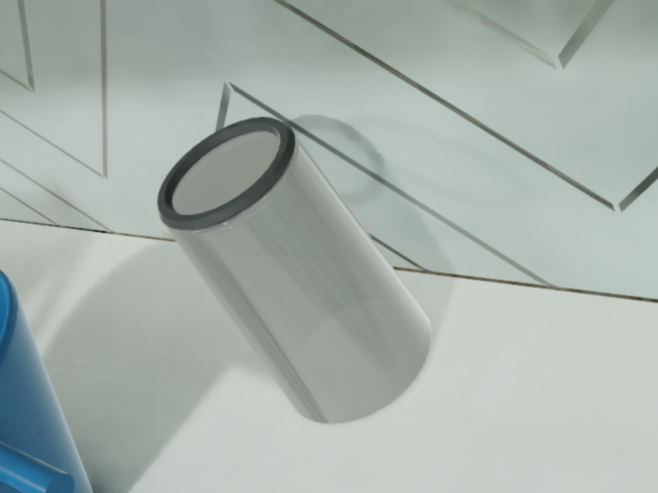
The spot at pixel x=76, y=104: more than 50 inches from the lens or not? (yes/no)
no
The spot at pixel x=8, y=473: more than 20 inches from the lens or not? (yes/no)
no
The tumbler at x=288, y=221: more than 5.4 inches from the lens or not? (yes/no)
yes
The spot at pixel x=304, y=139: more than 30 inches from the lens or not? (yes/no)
no
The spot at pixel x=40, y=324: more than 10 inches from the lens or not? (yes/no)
yes
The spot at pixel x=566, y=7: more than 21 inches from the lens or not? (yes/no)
no
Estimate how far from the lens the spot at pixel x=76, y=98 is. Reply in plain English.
The estimated depth of the spot at pixel x=76, y=98 from the camera is 18.1 inches.
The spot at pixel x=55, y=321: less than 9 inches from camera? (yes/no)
no
